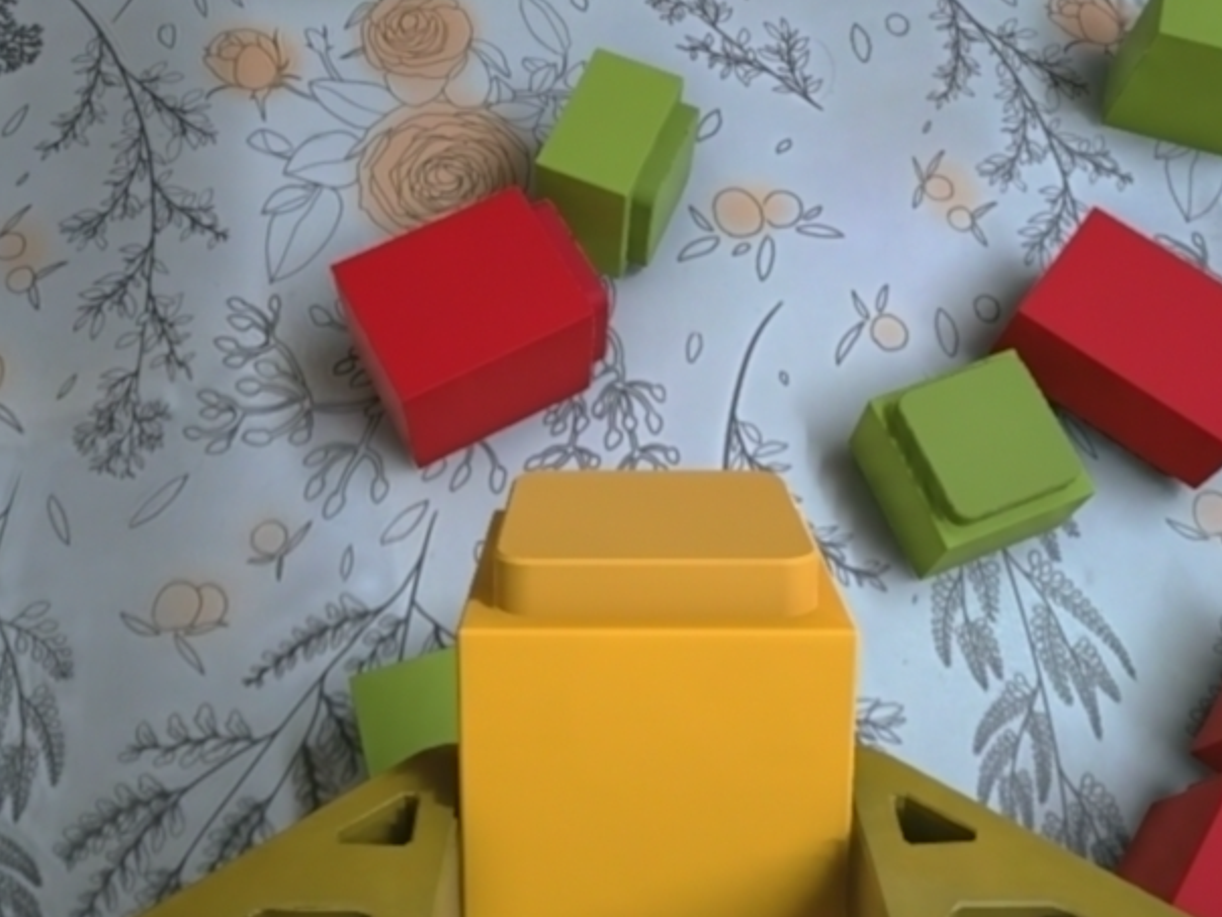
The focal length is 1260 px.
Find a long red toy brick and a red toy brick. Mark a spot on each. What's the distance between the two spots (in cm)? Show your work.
Long red toy brick: at (1166, 397), depth ~ 23.5 cm
Red toy brick: at (516, 286), depth ~ 23.0 cm
Offset across the image ~ 12.2 cm
Depth offset = 23.5 - 23.0 = 0.5 cm
Distance = sqrt(offset across the image**2 + depth offset**2) = sqrt(12.2**2 + 0.5**2) = 12.2 cm
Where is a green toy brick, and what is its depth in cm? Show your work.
Position in the image: (996, 430)
Edges: (880, 505), (1055, 417)
Size in pixels = sqrt((1055 - 880)**2 + (505 - 417)**2) = 196 px
Physical size ~ 3.7 cm
Distance = focal length * physical size / size in pixels = 1260 * 3.7 / 196 = 23.8 cm
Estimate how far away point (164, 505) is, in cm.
24.2
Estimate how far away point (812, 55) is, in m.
0.299
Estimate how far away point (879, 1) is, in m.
0.308
